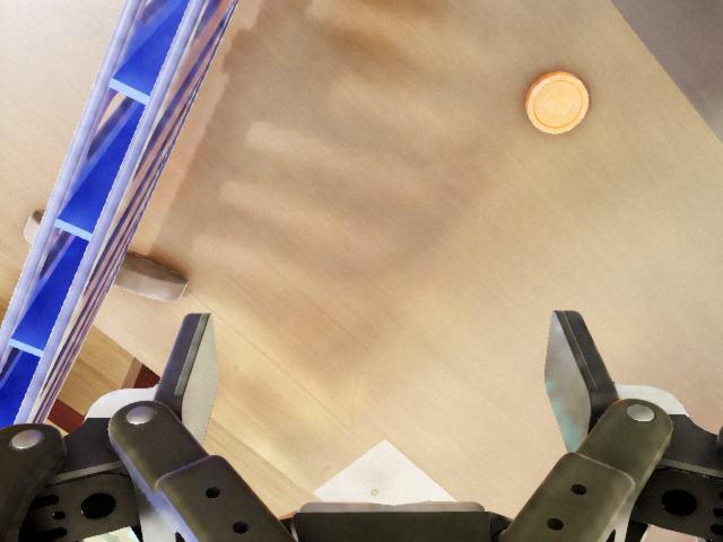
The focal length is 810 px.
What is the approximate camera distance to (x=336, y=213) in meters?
0.44

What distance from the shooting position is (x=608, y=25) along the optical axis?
0.40 metres

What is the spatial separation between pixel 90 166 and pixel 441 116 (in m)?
0.25

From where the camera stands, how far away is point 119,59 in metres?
0.16

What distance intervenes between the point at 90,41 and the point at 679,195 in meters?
0.32

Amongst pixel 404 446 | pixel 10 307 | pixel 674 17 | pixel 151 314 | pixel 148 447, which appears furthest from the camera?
pixel 404 446

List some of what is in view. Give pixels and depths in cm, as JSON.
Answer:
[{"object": "blue slatted panel", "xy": [67, 280], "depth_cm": 22.1}]

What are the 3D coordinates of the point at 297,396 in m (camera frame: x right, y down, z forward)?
(-0.040, 0.078, 0.502)

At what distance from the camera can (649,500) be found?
14.9 cm

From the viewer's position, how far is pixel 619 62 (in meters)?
0.41

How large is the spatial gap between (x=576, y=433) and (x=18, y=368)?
0.16 m

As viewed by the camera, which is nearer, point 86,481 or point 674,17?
point 86,481

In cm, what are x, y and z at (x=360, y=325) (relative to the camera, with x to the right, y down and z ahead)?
(0.0, 3.2, 47.8)

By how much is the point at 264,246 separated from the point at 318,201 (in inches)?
1.62

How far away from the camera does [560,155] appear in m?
0.43

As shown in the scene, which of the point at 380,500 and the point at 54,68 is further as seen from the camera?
the point at 380,500

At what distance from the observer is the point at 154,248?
455 millimetres

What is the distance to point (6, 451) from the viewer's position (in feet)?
0.46
